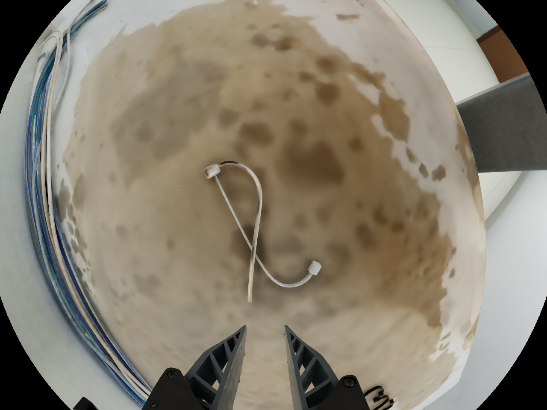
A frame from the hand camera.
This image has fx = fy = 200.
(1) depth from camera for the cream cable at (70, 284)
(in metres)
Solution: 0.139 metres
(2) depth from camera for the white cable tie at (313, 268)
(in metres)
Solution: 0.143 metres
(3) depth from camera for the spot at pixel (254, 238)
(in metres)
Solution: 0.139 metres
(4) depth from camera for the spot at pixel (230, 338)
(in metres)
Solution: 0.093 metres
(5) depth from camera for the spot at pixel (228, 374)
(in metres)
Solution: 0.063 metres
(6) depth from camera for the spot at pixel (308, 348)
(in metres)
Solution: 0.083 metres
